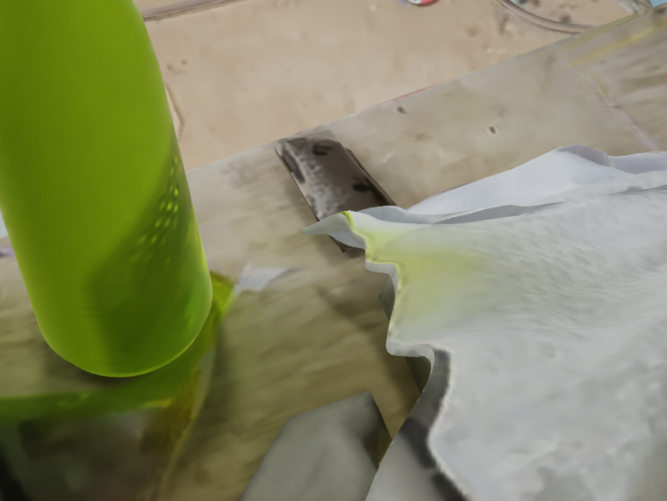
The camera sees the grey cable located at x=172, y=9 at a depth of 232.6cm.
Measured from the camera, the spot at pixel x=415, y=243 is 101.5cm away.
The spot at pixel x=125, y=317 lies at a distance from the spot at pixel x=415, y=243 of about 13.9cm.
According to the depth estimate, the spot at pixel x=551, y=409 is 86.3cm from the camera.
